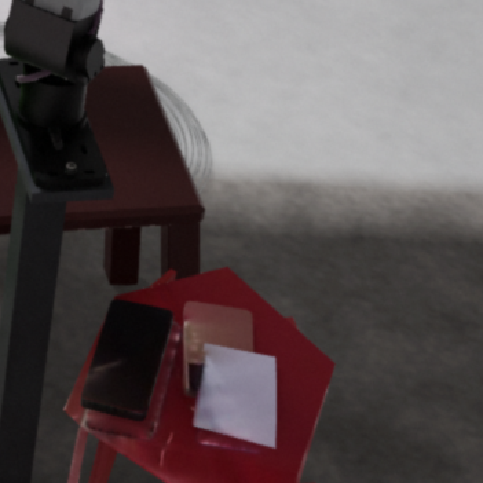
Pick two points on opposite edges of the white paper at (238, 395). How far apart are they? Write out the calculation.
Real size ≈ 7.5 cm
Edge pixels: (198, 389), (276, 401)
Size in the image = √((276 − 198)² + (401 − 389)²) = 79 px
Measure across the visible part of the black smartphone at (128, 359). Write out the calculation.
Real size ≈ 6.5 cm
Edge pixels: (95, 349), (159, 368)
Size in the image = √((159 − 95)² + (368 − 349)²) = 67 px
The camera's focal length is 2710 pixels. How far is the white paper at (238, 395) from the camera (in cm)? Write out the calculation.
Depth = focal length × real size ÷ size in the image = 2710 × 7.5 ÷ 79 = 257.3 cm
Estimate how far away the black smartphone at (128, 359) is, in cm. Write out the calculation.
Depth = focal length × real size ÷ size in the image = 2710 × 6.5 ÷ 67 = 262.9 cm
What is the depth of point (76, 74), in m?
2.548
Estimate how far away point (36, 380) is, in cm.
282.0
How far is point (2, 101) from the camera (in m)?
2.649
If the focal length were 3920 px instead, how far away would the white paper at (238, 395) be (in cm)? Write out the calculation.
Depth = focal length × real size ÷ size in the image = 3920 × 7.5 ÷ 79 = 372.2 cm
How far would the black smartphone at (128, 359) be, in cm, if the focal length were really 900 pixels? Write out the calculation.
Depth = focal length × real size ÷ size in the image = 900 × 6.5 ÷ 67 = 87.3 cm
